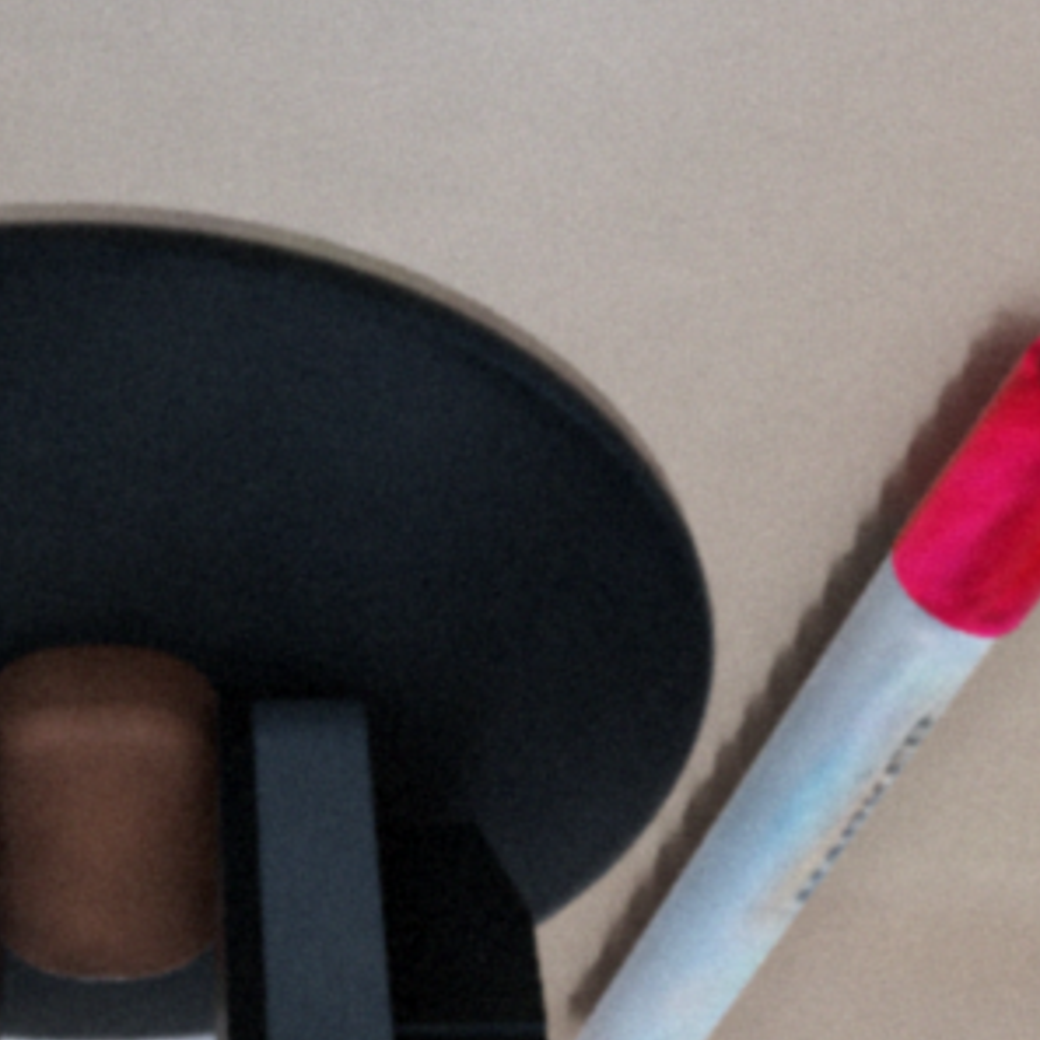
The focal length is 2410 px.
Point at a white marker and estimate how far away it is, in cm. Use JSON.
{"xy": [863, 730], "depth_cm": 28.2}
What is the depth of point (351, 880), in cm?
10.2
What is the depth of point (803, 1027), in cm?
35.4
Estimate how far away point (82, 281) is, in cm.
9.7
